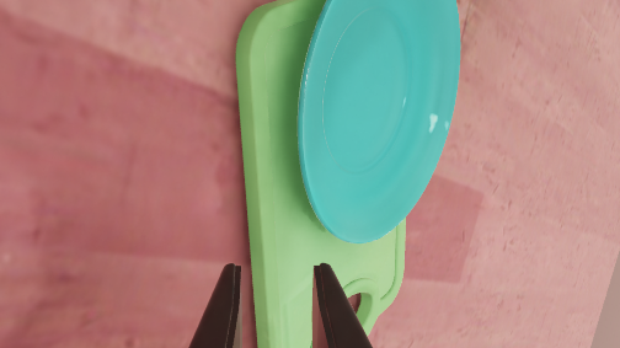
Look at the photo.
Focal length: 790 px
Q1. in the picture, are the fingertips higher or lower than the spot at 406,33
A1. Lower

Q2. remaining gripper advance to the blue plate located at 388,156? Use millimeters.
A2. Approximately 138 millimeters

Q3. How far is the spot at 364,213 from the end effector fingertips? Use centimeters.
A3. Approximately 13.2 centimeters

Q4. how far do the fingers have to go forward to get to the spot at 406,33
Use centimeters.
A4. Approximately 14.8 centimeters

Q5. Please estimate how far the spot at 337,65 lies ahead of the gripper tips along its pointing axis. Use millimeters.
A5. Approximately 116 millimeters

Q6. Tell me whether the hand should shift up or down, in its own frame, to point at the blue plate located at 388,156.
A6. Down

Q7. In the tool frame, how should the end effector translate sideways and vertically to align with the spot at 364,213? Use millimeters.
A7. Right 32 millimeters; down 43 millimeters

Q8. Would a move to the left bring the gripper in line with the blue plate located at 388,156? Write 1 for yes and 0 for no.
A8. 0

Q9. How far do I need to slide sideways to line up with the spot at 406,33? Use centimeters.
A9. Right 4.7 centimeters

